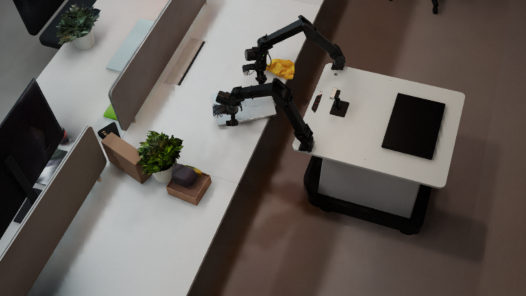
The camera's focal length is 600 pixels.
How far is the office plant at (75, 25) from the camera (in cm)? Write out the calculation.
Actual size ≈ 18.3 cm
Endpoints: (59, 23), (91, 28)
Size in the image = √((91 − 59)² + (28 − 23)²) = 32 px
Depth = focal length × actual size ÷ size in the image = 600 × 18.3 ÷ 32 = 343.1 cm
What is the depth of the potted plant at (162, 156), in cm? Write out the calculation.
Actual size ≈ 18.6 cm
Endpoints: (141, 147), (176, 162)
Size in the image = √((176 − 141)² + (162 − 147)²) = 38 px
Depth = focal length × actual size ÷ size in the image = 600 × 18.6 ÷ 38 = 293.7 cm
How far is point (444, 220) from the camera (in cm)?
368.5
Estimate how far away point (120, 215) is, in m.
2.951
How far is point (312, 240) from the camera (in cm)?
365.3
